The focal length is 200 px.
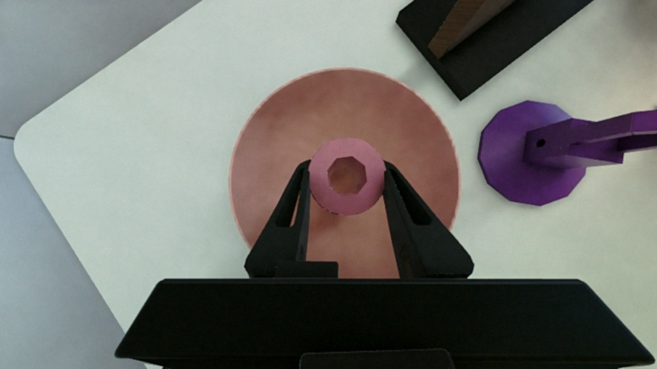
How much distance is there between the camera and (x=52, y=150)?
20.3 cm

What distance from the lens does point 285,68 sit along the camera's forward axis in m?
0.201

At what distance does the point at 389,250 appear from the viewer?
15.2 centimetres

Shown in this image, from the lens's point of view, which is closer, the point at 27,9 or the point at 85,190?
the point at 27,9

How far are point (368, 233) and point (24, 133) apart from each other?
1.205ft

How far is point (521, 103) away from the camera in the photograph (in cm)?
18.9

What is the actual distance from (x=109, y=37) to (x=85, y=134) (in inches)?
3.96

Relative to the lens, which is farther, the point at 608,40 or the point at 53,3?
the point at 608,40

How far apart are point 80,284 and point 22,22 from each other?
231mm

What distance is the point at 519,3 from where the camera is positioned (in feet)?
0.606

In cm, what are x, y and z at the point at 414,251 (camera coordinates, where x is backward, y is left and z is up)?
(-6.8, -3.0, -2.3)

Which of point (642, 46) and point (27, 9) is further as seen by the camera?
point (642, 46)

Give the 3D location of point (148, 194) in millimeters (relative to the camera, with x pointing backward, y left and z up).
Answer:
(-199, 184, -10)

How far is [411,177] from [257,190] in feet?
0.413

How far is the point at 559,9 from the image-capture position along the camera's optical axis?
0.184m

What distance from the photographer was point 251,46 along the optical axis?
0.663 feet

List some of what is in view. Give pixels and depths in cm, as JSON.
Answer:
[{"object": "cover", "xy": [535, 173], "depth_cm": 17.6}, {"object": "pink flanged spool", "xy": [333, 156], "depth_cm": 11.0}]

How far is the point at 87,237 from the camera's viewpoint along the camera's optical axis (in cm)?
19.9
